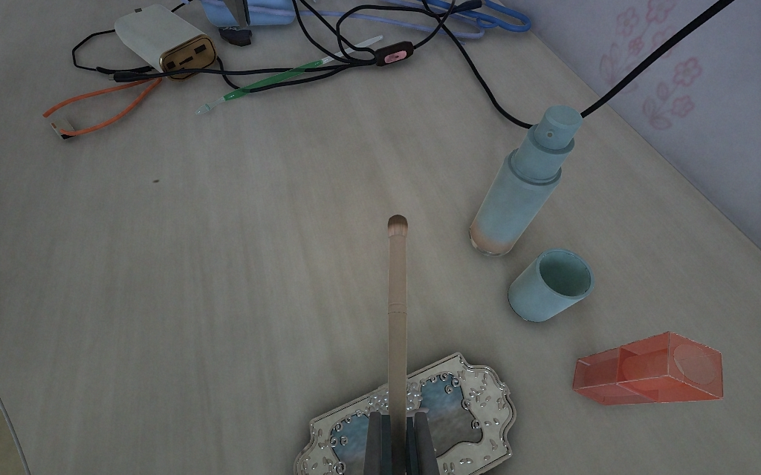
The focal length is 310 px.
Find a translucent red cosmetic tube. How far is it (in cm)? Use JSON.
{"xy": [684, 376], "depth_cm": 12.8}
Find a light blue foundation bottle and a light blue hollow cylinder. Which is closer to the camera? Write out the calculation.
Light blue foundation bottle: pixel (495, 236), depth ≈ 21.7 cm
Light blue hollow cylinder: pixel (554, 294), depth ≈ 17.4 cm
Comparison: 17.4 < 21.7
Closer: light blue hollow cylinder
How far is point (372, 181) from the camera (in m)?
0.276
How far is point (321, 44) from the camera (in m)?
0.384
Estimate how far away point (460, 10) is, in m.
0.384
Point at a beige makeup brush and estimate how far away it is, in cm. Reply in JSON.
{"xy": [397, 256], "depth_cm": 14.6}
